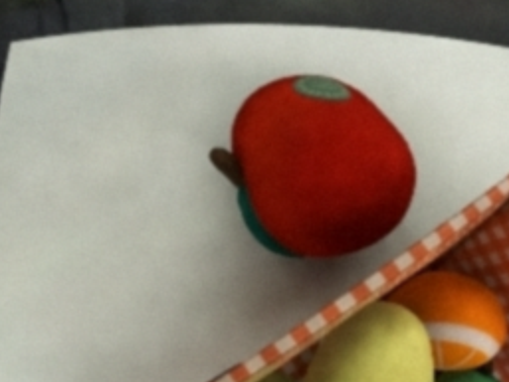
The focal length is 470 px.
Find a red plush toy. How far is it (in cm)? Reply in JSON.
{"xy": [325, 139], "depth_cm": 15.6}
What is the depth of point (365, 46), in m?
0.245
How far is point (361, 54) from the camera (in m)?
0.244
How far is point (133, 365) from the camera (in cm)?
22.3
